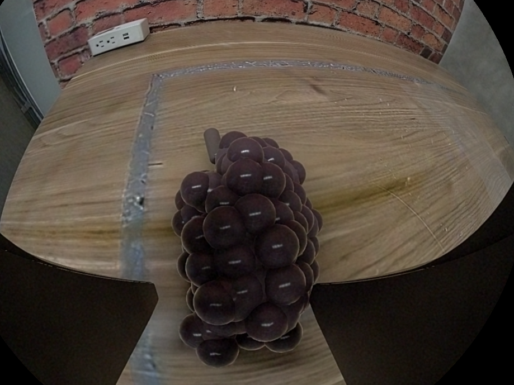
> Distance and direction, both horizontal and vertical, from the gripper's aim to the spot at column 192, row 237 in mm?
Left by 17 millimetres / up by 29 millimetres.
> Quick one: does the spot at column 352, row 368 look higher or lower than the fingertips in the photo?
Lower.
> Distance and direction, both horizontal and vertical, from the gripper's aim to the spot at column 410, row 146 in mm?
Right by 214 millimetres / up by 69 millimetres.
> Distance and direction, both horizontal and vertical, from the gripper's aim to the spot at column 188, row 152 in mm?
Left by 40 millimetres / up by 57 millimetres.
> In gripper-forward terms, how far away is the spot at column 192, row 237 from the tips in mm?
Around 6 millimetres.
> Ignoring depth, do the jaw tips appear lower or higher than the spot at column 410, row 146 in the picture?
Lower.
